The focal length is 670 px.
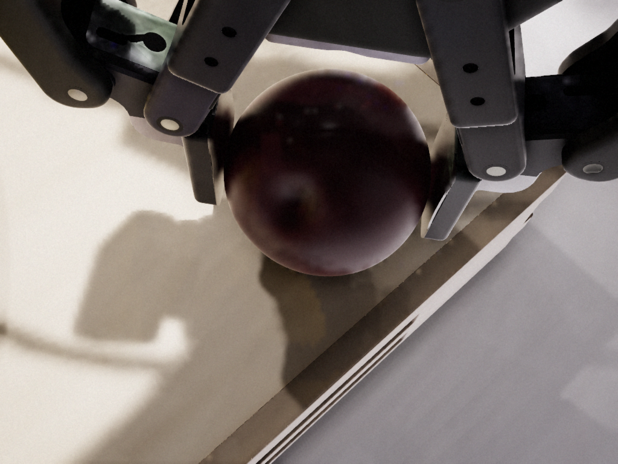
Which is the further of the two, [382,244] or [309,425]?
[309,425]

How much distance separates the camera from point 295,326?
195mm

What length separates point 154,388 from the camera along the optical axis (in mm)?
185

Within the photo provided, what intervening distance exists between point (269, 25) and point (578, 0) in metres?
0.273

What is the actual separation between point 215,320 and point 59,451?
5.3 cm

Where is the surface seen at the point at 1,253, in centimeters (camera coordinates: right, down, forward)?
(-9.1, 0.6, 19.9)

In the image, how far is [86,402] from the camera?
0.183 meters

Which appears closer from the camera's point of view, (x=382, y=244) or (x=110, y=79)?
(x=110, y=79)

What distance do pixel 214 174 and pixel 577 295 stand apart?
0.166 m

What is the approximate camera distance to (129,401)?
18.3 cm

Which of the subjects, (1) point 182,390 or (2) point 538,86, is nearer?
(2) point 538,86

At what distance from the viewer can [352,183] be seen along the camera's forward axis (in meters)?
0.153

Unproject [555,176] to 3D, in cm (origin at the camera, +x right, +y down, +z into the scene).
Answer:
(8.1, -1.8, 22.1)

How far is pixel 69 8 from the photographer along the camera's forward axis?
0.144 meters

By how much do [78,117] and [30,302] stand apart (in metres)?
0.064

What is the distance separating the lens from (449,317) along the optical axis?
25.6 cm

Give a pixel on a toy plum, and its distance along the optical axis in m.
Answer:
(318, 191), 0.155 m

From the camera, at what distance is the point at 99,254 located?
201 millimetres
